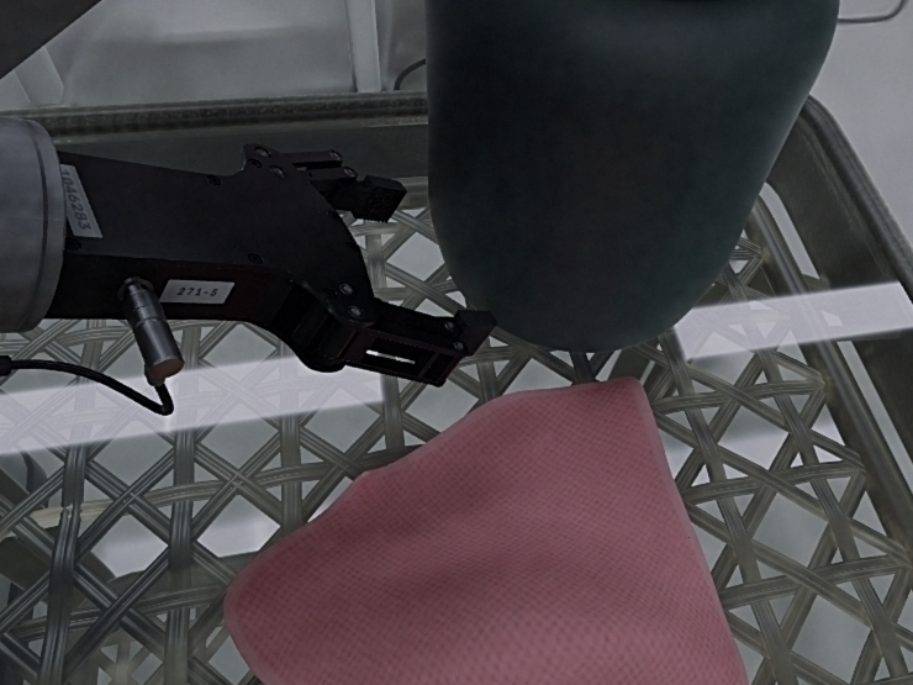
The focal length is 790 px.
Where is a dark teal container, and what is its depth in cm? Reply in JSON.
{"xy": [665, 96], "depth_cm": 22.3}
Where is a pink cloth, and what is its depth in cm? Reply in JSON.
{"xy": [508, 584], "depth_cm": 24.4}
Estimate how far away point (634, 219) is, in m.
0.264
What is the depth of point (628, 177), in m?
0.247
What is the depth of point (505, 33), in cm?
22.6
